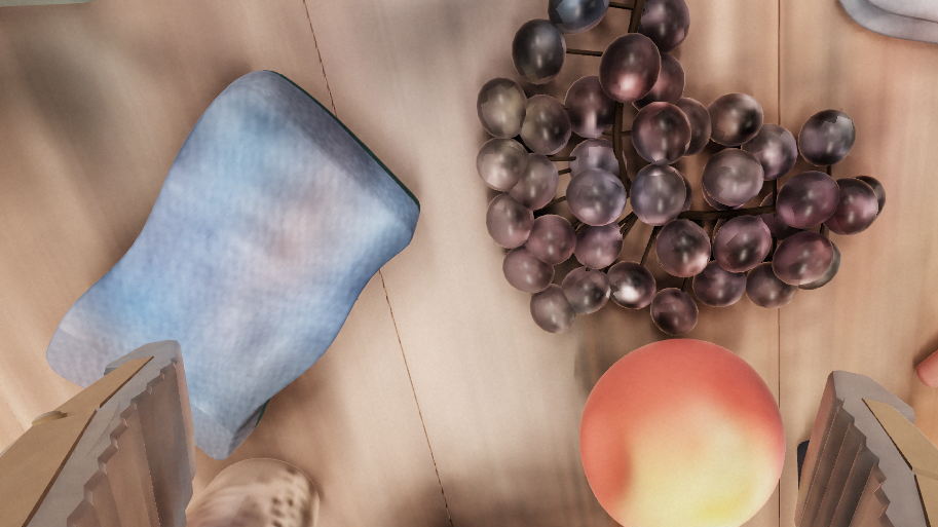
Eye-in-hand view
The up/down move of the end effector in its own frame that lines it up with the dark purple grapes at (657, 190) is 20 mm up.
The approach-axis offset between the TCP and the point at (205, 499) is 64 mm.
In the plane normal to the approach direction, the tool must move to align with the point at (205, 499) by 114 mm left and 91 mm down.
The forward offset of the blue sponge at (269, 279) from the gripper's fingertips along the tool axis is 67 mm.
The gripper's remaining advance to be level with the dark purple grapes at (657, 190) is 80 mm.
